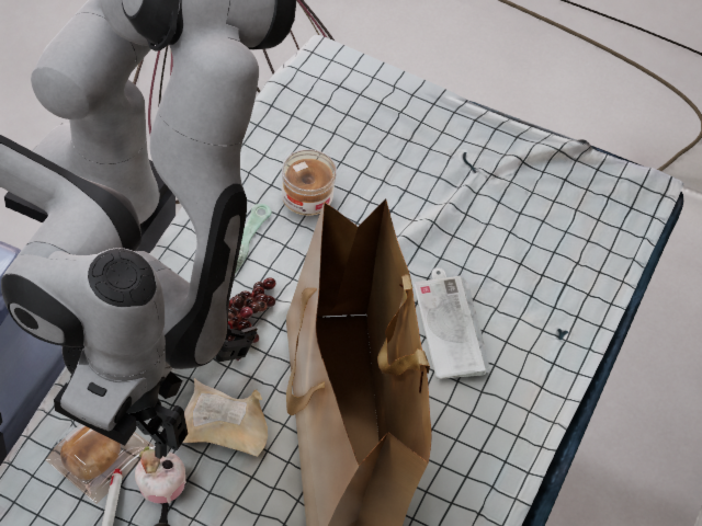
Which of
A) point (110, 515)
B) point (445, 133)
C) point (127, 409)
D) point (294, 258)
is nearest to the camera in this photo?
point (127, 409)

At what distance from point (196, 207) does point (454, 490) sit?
0.598 metres

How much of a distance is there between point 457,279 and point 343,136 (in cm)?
33.6

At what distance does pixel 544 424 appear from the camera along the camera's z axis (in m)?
2.403

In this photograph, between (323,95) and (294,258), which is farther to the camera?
(323,95)

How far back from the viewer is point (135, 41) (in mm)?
2183

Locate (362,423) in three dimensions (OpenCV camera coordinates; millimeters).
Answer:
(16, 230, 2378)

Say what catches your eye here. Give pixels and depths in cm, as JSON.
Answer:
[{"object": "brown paper bag", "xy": [349, 447], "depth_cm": 206.3}]

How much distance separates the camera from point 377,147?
8.830 ft

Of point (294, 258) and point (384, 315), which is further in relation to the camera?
point (294, 258)

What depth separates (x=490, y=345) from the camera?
247.7cm

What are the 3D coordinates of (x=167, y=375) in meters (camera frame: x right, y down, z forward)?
(-0.251, 0.153, 2.266)

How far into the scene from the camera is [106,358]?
5.841 feet

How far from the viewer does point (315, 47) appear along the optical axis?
110.87 inches

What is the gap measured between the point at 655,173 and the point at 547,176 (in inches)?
6.94

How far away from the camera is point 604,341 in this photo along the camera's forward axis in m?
2.495

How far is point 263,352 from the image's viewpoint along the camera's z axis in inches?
96.16

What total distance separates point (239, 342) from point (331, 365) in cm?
17.7
